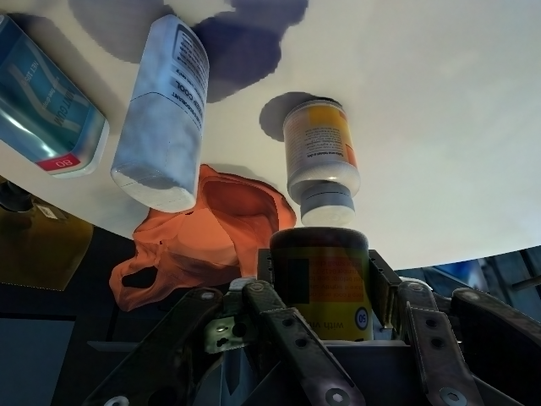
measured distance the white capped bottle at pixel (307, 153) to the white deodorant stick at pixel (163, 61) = 112mm
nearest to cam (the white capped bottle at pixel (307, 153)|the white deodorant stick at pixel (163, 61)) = the white deodorant stick
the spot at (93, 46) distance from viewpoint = 217mm
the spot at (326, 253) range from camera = 139mm
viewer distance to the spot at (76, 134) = 229mm
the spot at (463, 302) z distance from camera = 115mm
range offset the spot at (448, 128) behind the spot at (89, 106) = 48mm
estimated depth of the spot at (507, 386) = 103mm
